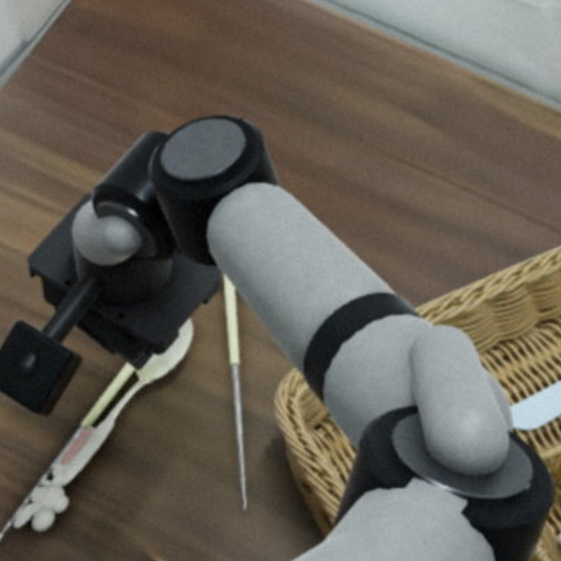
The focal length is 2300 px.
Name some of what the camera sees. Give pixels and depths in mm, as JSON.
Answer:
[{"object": "light blue knife", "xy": [534, 417], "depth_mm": 1507}, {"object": "rabbit-handled spoon", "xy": [48, 502], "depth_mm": 1462}, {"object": "cream-handled chopstick", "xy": [120, 377], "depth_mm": 1517}]

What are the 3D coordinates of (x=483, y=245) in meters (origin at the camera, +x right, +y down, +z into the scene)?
(0.140, -0.024, 1.594)

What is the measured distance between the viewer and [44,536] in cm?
146.3

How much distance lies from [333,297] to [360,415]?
0.07 m

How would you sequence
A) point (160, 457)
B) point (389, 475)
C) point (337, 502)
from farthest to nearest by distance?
point (160, 457), point (337, 502), point (389, 475)

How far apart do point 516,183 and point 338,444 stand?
0.830ft

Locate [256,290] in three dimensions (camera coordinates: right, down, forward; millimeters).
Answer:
(-12, 5, 1150)

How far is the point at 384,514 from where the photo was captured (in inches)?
37.38

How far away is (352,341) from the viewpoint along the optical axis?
42.76 inches

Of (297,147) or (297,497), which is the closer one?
(297,497)

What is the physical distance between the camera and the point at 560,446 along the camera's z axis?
143.8cm

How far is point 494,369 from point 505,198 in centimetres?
14.6

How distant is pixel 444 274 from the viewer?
158.0 cm

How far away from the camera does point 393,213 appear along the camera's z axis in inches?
63.26

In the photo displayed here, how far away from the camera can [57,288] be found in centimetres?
137.0

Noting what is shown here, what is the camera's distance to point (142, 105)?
165.4cm

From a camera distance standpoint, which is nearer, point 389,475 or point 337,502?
point 389,475

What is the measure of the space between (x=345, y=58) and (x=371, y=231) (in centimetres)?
15.4
